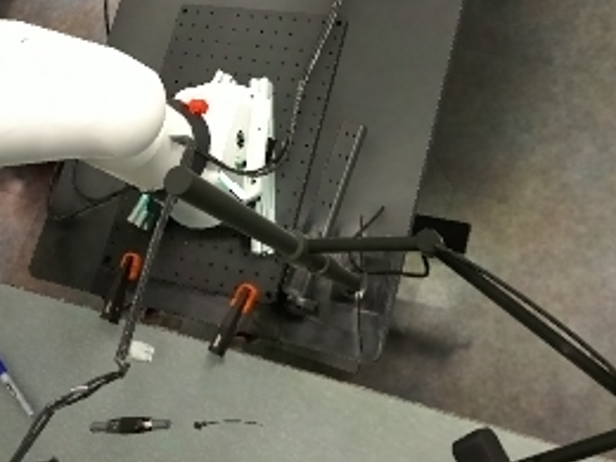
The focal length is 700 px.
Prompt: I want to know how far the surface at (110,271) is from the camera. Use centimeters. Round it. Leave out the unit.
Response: 112

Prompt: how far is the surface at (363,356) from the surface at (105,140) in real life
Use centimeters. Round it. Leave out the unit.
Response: 47

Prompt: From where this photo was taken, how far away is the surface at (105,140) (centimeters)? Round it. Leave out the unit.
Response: 67

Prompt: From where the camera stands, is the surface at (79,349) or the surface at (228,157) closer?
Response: surface at (228,157)

